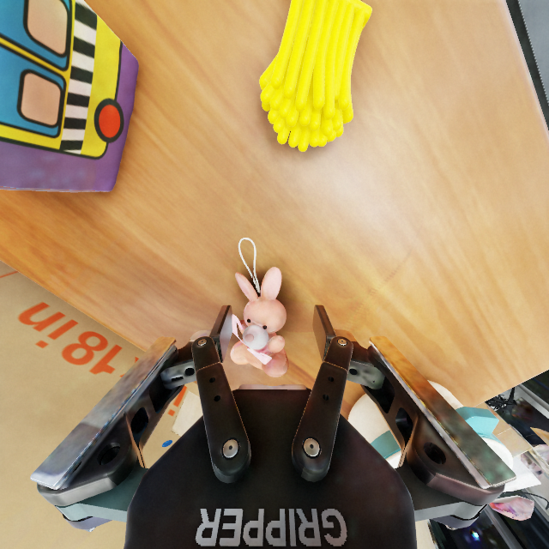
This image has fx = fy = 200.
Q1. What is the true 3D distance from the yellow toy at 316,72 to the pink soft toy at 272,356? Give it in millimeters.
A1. roughly 171 millimeters

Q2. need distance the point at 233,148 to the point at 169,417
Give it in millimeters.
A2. roughly 245 millimeters

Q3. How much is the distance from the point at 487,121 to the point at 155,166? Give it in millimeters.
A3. roughly 214 millimeters

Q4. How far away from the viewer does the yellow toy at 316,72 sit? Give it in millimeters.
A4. roughly 97 millimeters

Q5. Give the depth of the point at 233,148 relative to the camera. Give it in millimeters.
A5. roughly 128 millimeters

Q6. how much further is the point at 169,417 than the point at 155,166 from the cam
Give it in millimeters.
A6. roughly 67 millimeters

